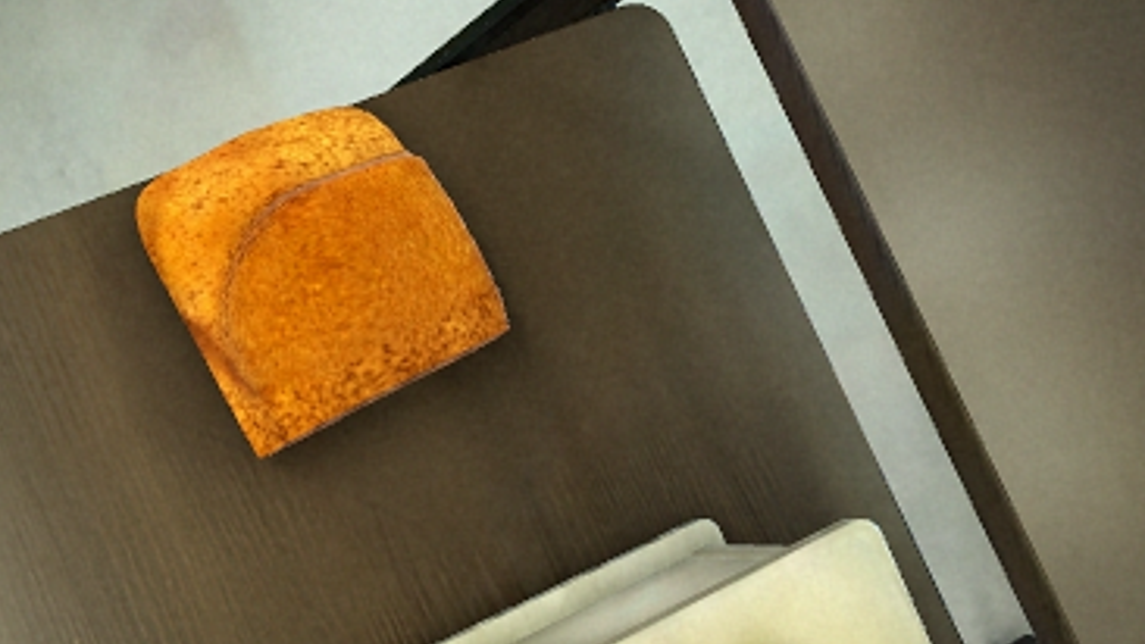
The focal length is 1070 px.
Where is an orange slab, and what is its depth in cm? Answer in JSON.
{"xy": [273, 220], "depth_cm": 35.7}
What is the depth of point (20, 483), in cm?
37.8
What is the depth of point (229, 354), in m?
0.362
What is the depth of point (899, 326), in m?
0.324
